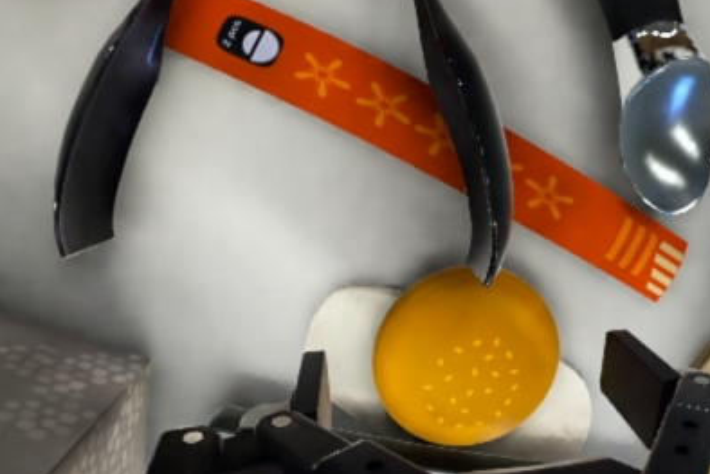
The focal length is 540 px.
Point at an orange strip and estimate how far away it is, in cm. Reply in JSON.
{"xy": [282, 49], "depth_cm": 17.4}
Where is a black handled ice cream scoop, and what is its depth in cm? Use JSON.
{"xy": [658, 80], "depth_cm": 16.2}
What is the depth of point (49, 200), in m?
0.189
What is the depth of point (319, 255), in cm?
19.5
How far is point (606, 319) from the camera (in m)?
0.202
